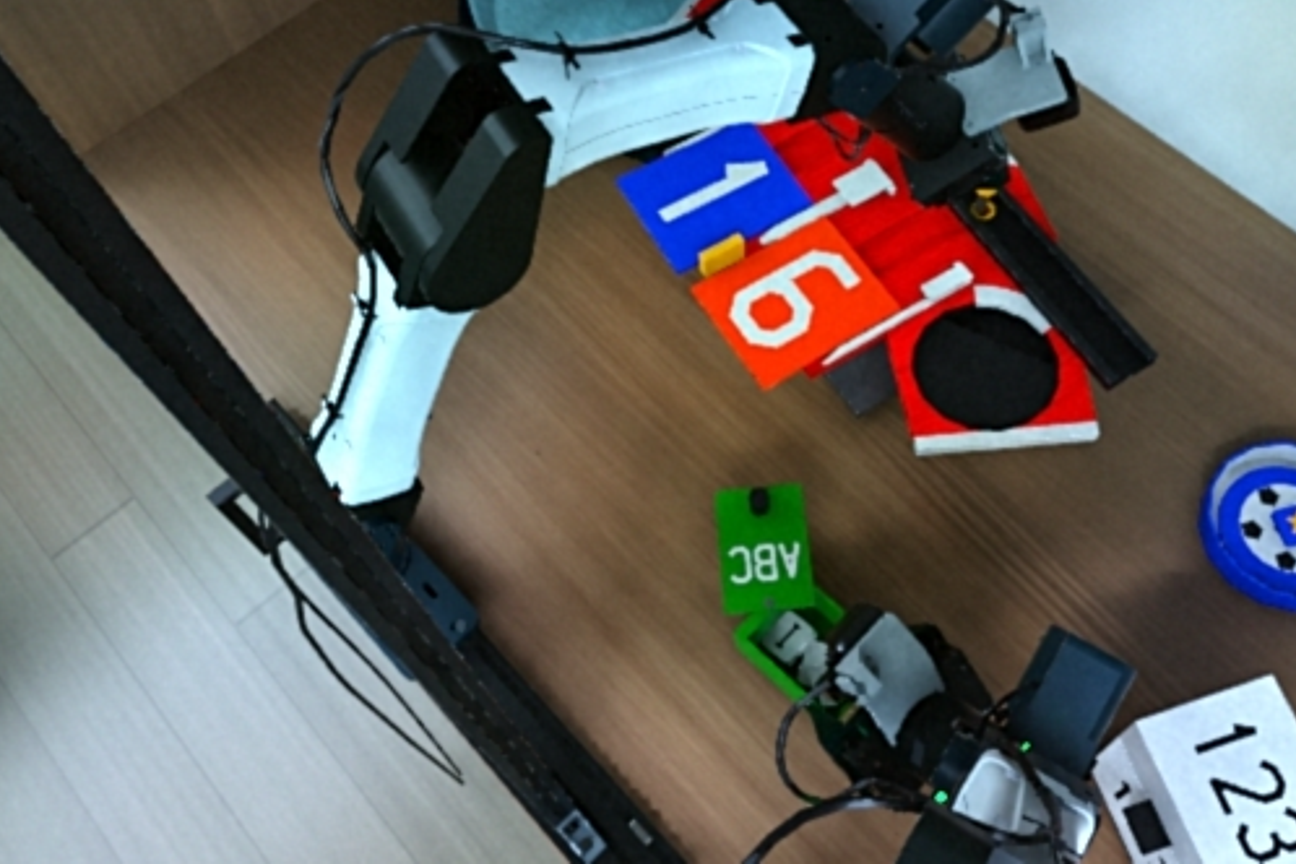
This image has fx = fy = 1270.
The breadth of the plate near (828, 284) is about 12.6 cm.
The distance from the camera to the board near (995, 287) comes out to 97.2 cm.
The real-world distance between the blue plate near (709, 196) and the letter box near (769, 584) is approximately 31.3 cm.
